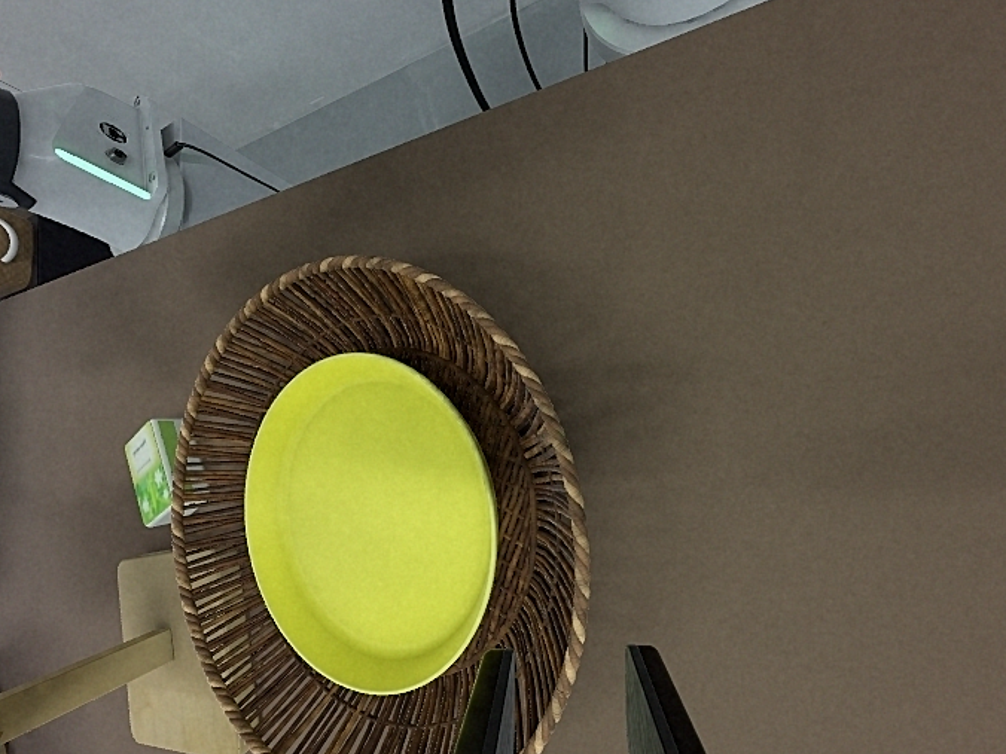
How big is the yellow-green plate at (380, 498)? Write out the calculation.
Real size ≈ 18.8 cm
Edges: (371, 353), (371, 694)
Apparent size = 694 - 353 = 341 px
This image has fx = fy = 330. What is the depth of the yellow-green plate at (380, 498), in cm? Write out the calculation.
Distance from the camera = focal length · real size / apparent size = 330 · 18.8 / 341 = 18.2 cm
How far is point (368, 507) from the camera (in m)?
0.204
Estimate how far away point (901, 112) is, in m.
0.130
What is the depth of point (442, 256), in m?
0.205
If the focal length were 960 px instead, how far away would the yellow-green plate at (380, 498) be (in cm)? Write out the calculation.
Distance from the camera = focal length · real size / apparent size = 960 · 18.8 / 341 = 52.9 cm
